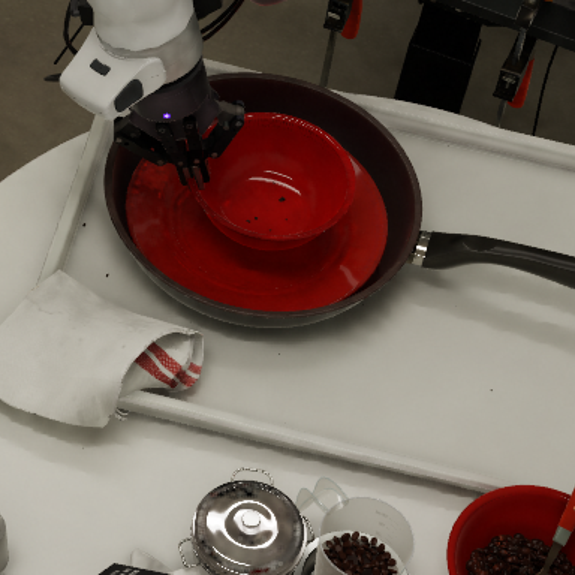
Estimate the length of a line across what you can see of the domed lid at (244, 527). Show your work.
True size ≈ 9.6 cm
Edge pixels: (193, 527), (303, 527)
Apparent size = 303 − 193 = 110 px
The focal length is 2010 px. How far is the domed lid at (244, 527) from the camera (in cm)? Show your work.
Depth = focal length × true size ÷ apparent size = 2010 × 9.6 ÷ 110 = 175.4 cm
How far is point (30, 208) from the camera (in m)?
1.968
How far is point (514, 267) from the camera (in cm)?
192.5
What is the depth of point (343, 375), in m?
1.899
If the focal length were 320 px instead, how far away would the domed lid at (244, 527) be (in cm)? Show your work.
Depth = focal length × true size ÷ apparent size = 320 × 9.6 ÷ 110 = 27.9 cm
